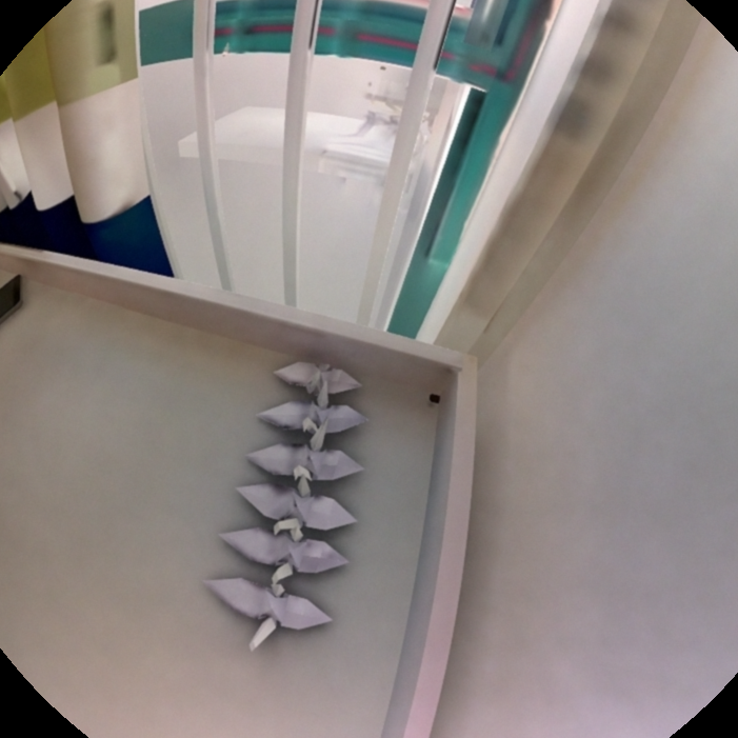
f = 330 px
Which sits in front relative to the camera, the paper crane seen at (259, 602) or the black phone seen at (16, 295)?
The paper crane.
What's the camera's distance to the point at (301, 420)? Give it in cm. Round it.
22 cm.
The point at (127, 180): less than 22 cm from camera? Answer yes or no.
No.
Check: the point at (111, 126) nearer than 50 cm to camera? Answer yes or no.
Yes.
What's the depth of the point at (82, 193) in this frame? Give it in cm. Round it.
25 cm.
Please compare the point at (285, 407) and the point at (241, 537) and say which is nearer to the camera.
The point at (241, 537).
